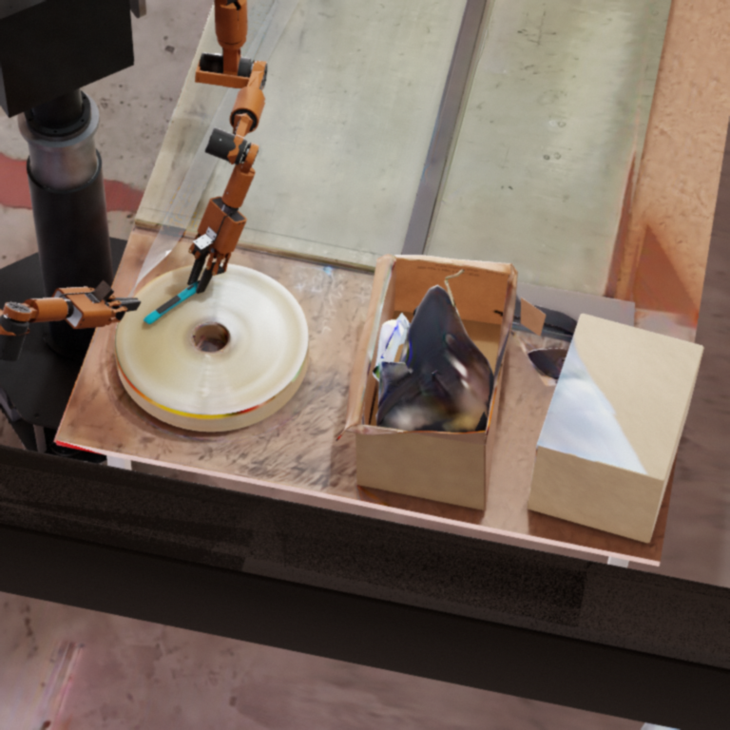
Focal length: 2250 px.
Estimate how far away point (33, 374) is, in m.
5.101
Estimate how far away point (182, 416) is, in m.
4.511
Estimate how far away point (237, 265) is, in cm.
472.4
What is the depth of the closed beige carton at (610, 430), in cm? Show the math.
True size ≈ 40.0 cm
Edges: (584, 525), (640, 328)
Size in pixels = sqrt((640 - 584)^2 + (525 - 328)^2) = 205 px
Distance from the camera = focal length * true size / size in pixels = 2250 * 40.0 / 205 = 439.0 cm
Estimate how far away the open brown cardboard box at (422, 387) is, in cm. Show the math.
True size ≈ 49.6 cm
Edges: (408, 495), (441, 257)
Size in pixels = sqrt((441 - 408)^2 + (495 - 257)^2) = 240 px
Distance from the camera = focal length * true size / size in pixels = 2250 * 49.6 / 240 = 465.0 cm
